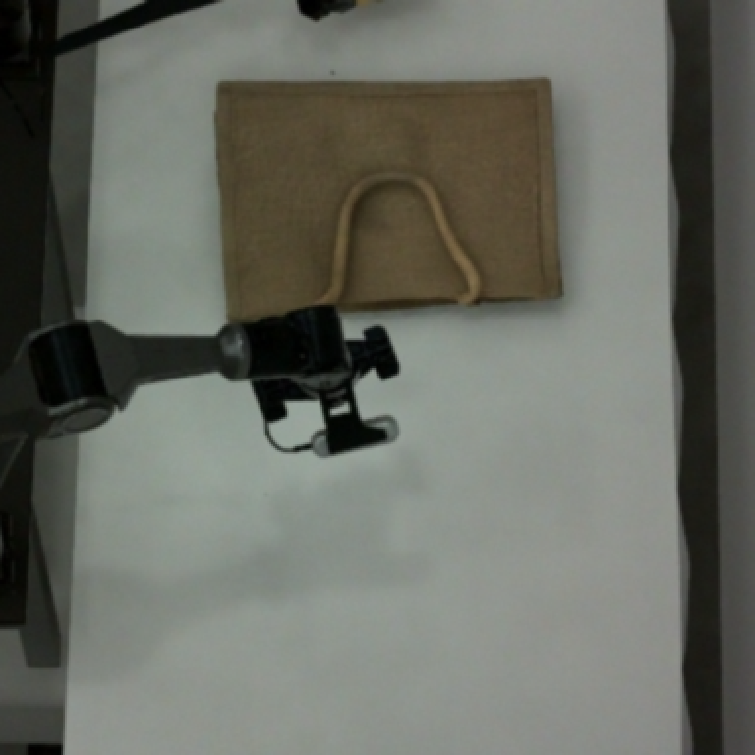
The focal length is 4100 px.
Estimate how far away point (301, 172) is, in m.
4.497
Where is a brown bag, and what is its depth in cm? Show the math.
Position in the image: (419, 166)
Edges: (220, 202), (556, 183)
Span in the image = √((556 - 220)² + (202 - 183)²) = 337 px
True span ≈ 36.8 cm
Distance = focal length · true span / span in the image = 4100 · 36.8 / 337 = 447.7 cm
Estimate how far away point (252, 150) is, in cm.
450.3
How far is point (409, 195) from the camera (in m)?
4.481
